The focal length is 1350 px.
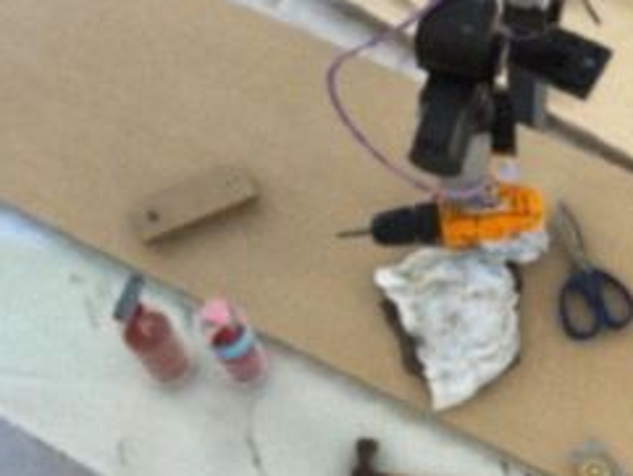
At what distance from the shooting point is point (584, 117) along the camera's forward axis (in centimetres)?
249.5

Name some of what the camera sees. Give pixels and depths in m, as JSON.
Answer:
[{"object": "white rag", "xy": [471, 324], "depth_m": 1.580}]

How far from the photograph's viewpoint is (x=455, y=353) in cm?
157.4

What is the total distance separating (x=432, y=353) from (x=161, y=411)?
32.9 cm

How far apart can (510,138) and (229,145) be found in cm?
45.7

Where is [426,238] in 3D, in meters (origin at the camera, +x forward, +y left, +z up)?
(1.454, -0.119, 0.000)

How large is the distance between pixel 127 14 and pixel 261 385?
56.3 cm

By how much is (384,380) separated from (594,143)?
109.9 cm

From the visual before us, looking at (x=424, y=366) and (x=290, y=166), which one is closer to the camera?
(x=424, y=366)

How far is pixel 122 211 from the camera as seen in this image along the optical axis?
5.674ft

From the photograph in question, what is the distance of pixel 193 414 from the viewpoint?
162.2 cm

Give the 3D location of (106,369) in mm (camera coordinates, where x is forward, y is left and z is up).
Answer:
(1662, 252, -158)

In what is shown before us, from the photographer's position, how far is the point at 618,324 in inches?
61.49

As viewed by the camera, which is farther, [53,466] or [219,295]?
[53,466]

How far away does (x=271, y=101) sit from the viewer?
1.768m

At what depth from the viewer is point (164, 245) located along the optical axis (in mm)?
1701

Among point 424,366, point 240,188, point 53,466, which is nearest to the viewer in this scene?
point 424,366

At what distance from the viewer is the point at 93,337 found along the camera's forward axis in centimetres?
168.2
